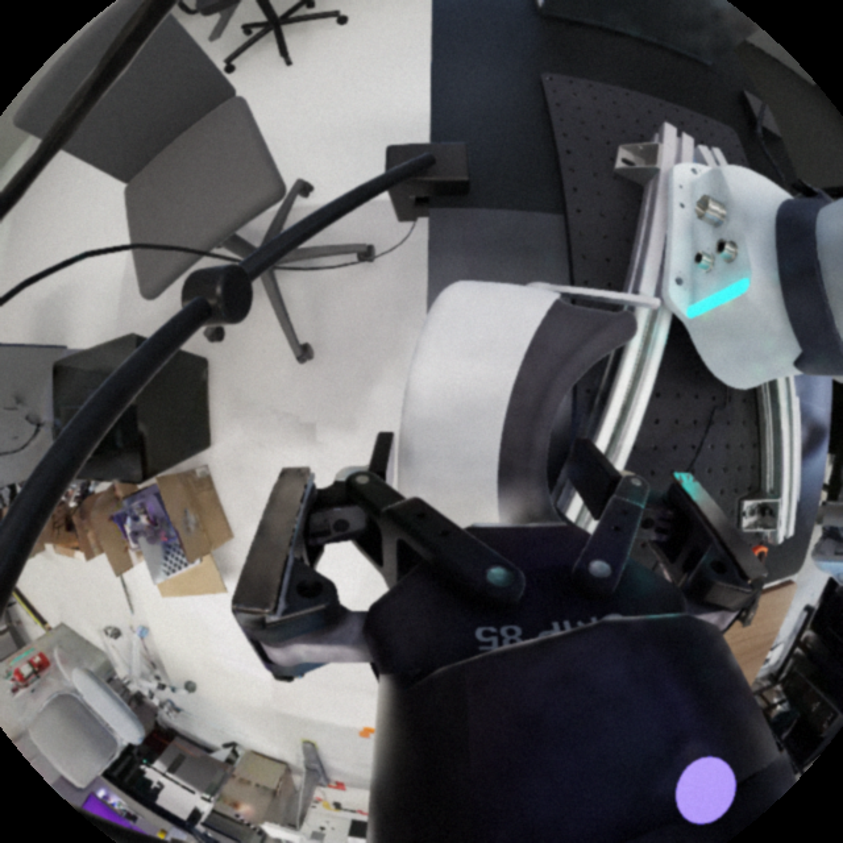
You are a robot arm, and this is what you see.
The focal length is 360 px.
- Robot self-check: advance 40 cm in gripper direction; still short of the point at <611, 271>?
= No.
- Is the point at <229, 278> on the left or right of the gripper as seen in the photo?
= left
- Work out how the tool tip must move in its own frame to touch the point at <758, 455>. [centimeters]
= 35.7 right, 7.1 down and 9.5 forward
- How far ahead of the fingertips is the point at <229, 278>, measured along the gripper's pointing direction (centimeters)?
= 2.2
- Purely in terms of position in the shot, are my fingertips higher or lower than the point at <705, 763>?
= Higher.
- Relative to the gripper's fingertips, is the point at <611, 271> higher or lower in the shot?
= Higher.
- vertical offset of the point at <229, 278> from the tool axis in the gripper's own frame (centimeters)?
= 8.3 up
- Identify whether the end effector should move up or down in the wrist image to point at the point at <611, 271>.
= up
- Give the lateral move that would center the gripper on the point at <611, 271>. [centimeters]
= 14.8 right
